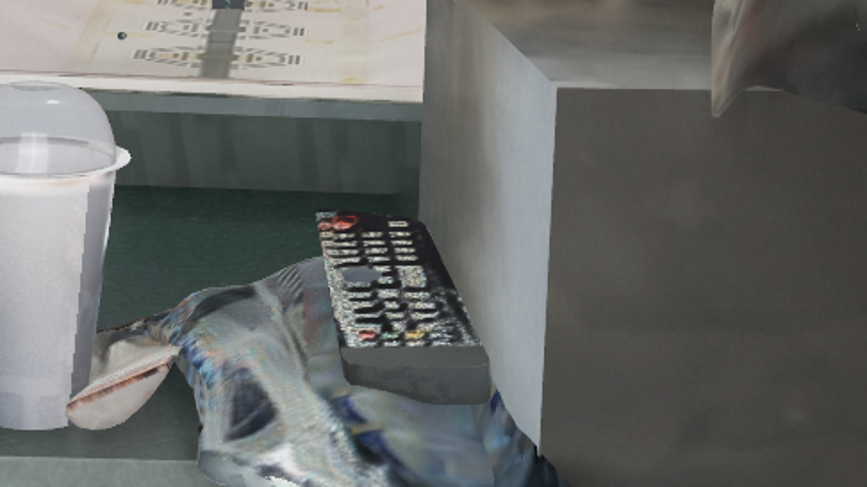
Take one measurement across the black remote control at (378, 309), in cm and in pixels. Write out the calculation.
Physical span ≈ 4.7 cm
Edges: (333, 318), (458, 295)
Span in pixels = √((458 − 333)² + (318 − 295)²) = 127 px
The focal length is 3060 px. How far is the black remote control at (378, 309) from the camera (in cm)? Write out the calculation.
Depth = focal length × physical span / span in pixels = 3060 × 4.7 / 127 = 113.2 cm
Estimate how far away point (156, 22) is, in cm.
178.8
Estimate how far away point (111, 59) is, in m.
1.68
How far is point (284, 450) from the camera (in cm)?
106.0
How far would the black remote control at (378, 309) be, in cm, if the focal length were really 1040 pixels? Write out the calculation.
Depth = focal length × physical span / span in pixels = 1040 × 4.7 / 127 = 38.5 cm
